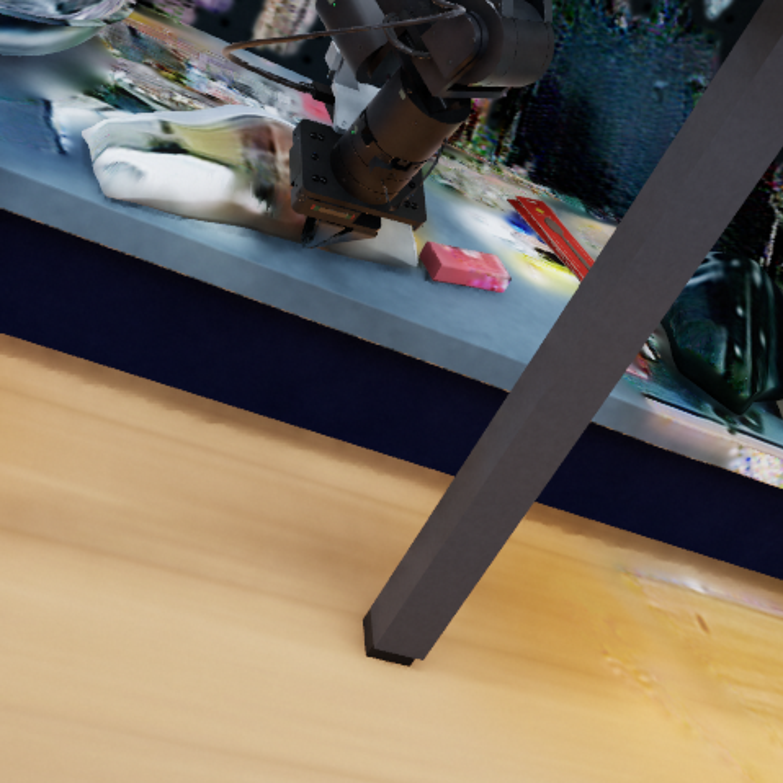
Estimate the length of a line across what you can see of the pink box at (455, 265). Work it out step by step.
Actual size ≈ 8.6 cm
Edges: (420, 258), (511, 277)
Size in pixels = sqrt((511 - 420)^2 + (277 - 258)^2) = 93 px
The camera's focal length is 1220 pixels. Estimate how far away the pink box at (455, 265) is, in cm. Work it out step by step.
Distance from the camera = focal length * actual size / size in pixels = 1220 * 8.6 / 93 = 112.8 cm
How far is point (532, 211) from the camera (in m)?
1.296
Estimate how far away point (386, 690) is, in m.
0.919
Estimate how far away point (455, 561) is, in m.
0.884
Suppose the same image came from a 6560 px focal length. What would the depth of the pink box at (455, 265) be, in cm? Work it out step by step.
Distance from the camera = focal length * actual size / size in pixels = 6560 * 8.6 / 93 = 606.6 cm
